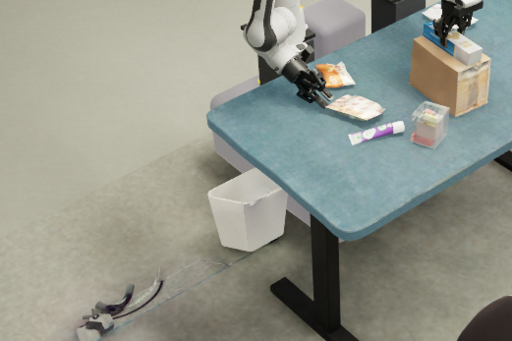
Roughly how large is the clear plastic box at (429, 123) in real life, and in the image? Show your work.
Actual span ≈ 12.7 cm
Edge pixels: (423, 145), (435, 103)
Span in the image = √((435 - 423)² + (145 - 103)²) = 44 px
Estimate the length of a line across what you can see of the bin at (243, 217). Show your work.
Actual span ≈ 27.8 cm
Edge pixels: (233, 178), (267, 243)
Span in the image = √((267 - 233)² + (243 - 178)²) = 73 px
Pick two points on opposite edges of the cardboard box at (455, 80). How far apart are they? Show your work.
Actual span ≈ 25.5 cm
Edge pixels: (410, 68), (488, 90)
Span in the image = √((488 - 410)² + (90 - 68)²) = 81 px
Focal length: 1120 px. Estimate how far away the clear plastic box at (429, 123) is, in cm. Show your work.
Distance = focal length · actual span / span in the image = 1120 · 12.7 / 44 = 323.3 cm
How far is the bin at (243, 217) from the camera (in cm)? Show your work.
Distance = focal length · actual span / span in the image = 1120 · 27.8 / 73 = 426.5 cm
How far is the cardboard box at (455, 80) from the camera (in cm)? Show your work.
Distance = focal length · actual span / span in the image = 1120 · 25.5 / 81 = 352.6 cm
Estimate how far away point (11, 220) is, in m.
4.224
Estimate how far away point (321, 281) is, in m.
3.552
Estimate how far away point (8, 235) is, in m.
4.158
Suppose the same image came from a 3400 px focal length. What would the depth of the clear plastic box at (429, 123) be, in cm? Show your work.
Distance = focal length · actual span / span in the image = 3400 · 12.7 / 44 = 981.4 cm
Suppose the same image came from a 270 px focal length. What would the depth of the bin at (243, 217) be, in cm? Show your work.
Distance = focal length · actual span / span in the image = 270 · 27.8 / 73 = 102.8 cm
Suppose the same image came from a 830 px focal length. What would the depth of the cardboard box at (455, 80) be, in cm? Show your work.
Distance = focal length · actual span / span in the image = 830 · 25.5 / 81 = 261.3 cm
